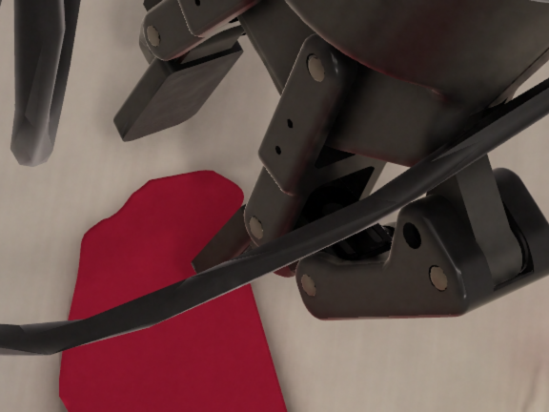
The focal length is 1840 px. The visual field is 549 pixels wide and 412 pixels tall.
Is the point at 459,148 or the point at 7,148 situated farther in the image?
the point at 7,148

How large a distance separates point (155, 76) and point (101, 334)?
0.121m

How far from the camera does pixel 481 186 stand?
363mm

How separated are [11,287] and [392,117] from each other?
0.474 ft

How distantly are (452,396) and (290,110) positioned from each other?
0.138m

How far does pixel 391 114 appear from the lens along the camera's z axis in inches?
14.18

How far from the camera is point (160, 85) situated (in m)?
0.431

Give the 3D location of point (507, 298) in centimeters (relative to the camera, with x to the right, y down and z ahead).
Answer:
(6.4, 2.5, 50.0)

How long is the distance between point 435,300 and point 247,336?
0.114 meters

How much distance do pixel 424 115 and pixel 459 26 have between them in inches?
1.48

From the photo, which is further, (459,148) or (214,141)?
(214,141)

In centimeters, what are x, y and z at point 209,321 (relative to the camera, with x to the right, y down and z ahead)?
(-1.7, 3.0, 47.0)

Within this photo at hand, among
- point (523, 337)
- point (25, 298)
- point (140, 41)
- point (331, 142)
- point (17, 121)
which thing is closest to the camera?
point (17, 121)

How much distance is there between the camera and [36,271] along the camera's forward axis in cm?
47.0

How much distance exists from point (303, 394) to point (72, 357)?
61mm

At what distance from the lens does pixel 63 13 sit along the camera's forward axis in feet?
0.559

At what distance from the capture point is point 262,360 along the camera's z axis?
0.469 metres

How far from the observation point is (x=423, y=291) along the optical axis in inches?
14.45

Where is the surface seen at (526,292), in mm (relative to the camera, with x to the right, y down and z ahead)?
(69, 24, 502)

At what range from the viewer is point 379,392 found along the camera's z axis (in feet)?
1.582

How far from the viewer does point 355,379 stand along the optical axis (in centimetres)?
48.2

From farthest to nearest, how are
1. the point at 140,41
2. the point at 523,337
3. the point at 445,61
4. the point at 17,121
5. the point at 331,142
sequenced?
1. the point at 523,337
2. the point at 140,41
3. the point at 331,142
4. the point at 445,61
5. the point at 17,121

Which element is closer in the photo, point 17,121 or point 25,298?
point 17,121
